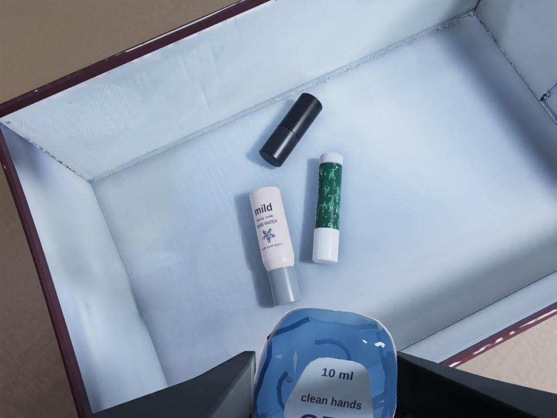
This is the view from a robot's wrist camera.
1. What's the length of the vector from the spot at (238,416) to the spot at (166,284)? (in m) Number only.
0.217
2. What's the length of the vector from the pink lotion tube located at (268,210) to the black lipstick tube located at (283,148)? (in m) Number only.
0.043
3. What's the length of the vector from the spot at (169,107) to the spot at (302,395)? (in m) Number only.
0.209
4. What's the length of the vector from the spot at (175,246) to the spot at (327,31)? (in m) Number only.
0.163
